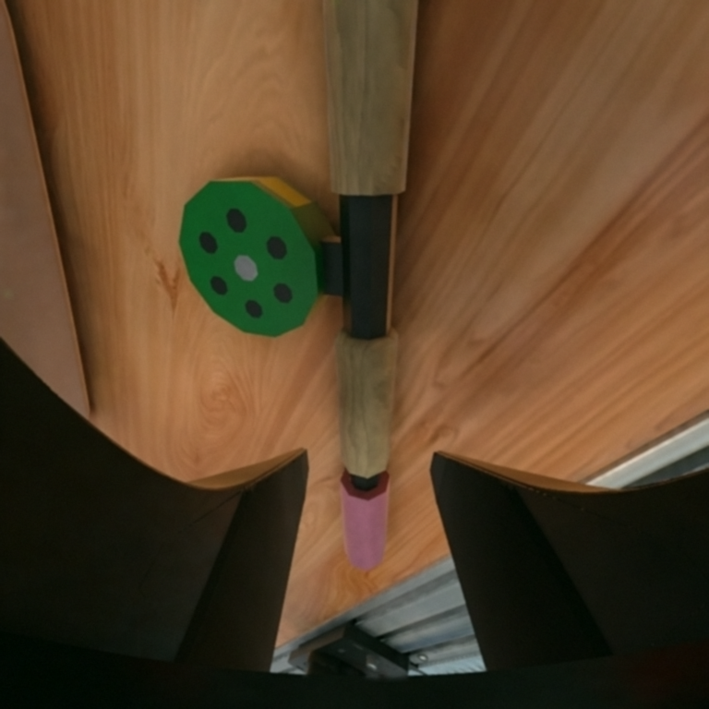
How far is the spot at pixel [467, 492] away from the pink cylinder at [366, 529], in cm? 9.7 cm.
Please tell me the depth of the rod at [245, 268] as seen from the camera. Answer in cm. 10.7 cm.
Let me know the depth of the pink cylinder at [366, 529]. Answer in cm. 16.5 cm.
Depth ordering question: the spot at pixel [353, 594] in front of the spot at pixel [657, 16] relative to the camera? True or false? False.
